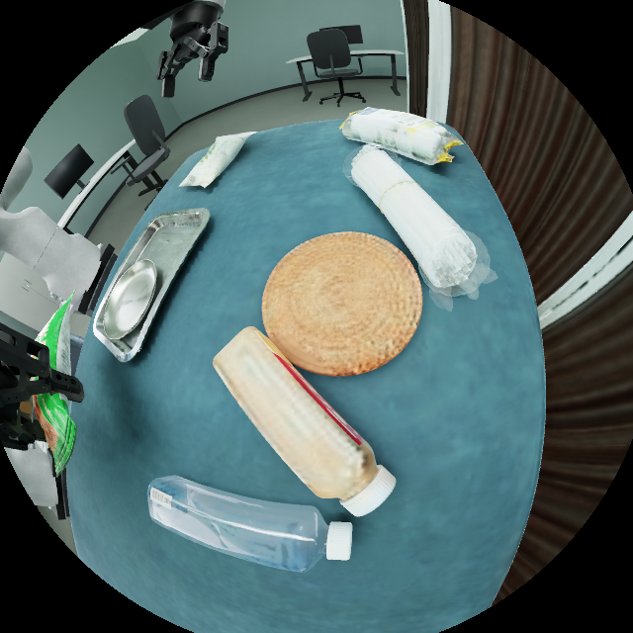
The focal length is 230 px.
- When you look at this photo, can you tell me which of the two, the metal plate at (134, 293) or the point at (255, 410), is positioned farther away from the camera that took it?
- The metal plate at (134, 293) is farther.
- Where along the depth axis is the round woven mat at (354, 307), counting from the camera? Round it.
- 8 inches, roughly.
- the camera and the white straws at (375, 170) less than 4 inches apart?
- no
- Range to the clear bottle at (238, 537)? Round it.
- The clear bottle at (238, 537) sits about 4 inches away.
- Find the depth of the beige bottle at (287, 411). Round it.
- Roughly 6 inches from the viewpoint.
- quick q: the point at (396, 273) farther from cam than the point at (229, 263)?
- no
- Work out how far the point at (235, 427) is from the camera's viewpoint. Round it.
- About 7 inches from the camera.
